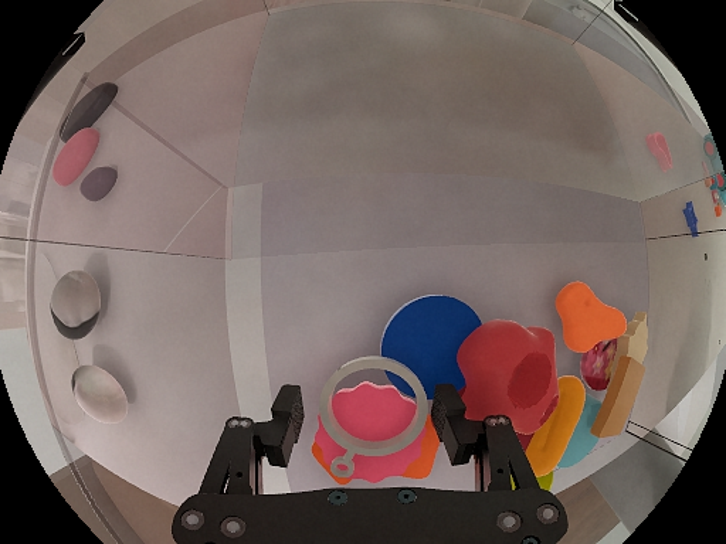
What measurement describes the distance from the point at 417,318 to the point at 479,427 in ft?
0.18

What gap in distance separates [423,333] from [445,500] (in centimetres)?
7.4

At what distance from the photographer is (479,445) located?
0.07 m

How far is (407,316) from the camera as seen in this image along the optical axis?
0.11 metres

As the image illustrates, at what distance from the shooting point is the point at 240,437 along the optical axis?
0.06 meters

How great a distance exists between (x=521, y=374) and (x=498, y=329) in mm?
37

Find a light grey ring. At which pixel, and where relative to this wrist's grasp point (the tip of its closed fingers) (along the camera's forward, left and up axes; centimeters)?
(329,418), offset (0.3, 1.7, -0.8)

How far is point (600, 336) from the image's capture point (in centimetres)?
10.8

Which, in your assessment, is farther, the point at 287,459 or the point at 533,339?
the point at 533,339

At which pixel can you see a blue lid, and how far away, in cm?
(416,337), 11.0 cm

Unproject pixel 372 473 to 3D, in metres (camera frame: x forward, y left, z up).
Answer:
(0.099, -0.004, -0.098)

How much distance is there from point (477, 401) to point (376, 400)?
4.6 centimetres

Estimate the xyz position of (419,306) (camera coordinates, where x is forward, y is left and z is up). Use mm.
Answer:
(111, -24, -15)

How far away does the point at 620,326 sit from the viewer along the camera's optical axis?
106mm

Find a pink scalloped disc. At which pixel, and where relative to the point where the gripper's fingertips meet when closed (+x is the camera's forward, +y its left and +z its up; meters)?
(384, 410), offset (0.011, -0.008, -0.008)

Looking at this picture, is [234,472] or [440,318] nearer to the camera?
[234,472]

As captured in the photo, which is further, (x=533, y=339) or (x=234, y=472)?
(x=533, y=339)

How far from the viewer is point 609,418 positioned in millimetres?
84

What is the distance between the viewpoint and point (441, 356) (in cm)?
11.0

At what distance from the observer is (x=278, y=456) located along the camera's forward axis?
0.07 metres
